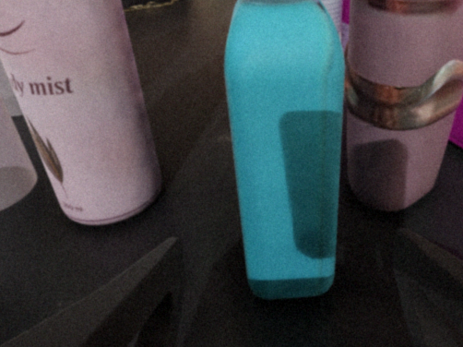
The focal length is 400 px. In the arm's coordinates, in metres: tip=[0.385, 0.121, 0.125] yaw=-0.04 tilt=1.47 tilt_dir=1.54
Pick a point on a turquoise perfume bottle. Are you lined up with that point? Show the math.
Turquoise perfume bottle: at (289, 238)
Going straight down, the gripper lands: below the image
Gap right in the image ≈ 0.000 m
Gap up in the image ≈ 0.016 m
Image right, in the arm's axes = (cos(yaw), sin(yaw)) = (cos(-0.04), sin(-0.04)) = (0.999, -0.040)
Image up, in the arm's axes = (-sin(yaw), cos(yaw)) = (0.040, 0.999)
Move = gap right × image right + gap up × image up = 0.000 × (0.999, -0.040) + 0.016 × (0.040, 0.999) = (0.001, 0.016) m
Goal = tip + move = (0.385, 0.121) + (0.001, 0.016) = (0.386, 0.137) m
Distance to move = √(0.001² + 0.016²) = 0.016 m
Lined up (within 0.02 m)? 0.016 < 0.02, so yes
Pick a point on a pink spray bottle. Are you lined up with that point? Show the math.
Pink spray bottle: at (79, 113)
Going straight down, the gripper lands: below the image
Gap right in the image ≈ -0.086 m
Gap up in the image ≈ 0.070 m
Image right, in the arm's axes = (cos(yaw), sin(yaw)) = (cos(-0.04), sin(-0.04)) = (0.999, -0.040)
Image up, in the arm's axes = (-sin(yaw), cos(yaw)) = (0.040, 0.999)
Move = gap right × image right + gap up × image up = -0.086 × (0.999, -0.040) + 0.070 × (0.040, 0.999) = (-0.083, 0.073) m
Goal = tip + move = (0.385, 0.121) + (-0.083, 0.073) = (0.302, 0.194) m
Distance to move = √((-0.083)² + 0.073²) = 0.111 m
Lined up (within 0.02 m)? 0.111 ≥ 0.02, so no
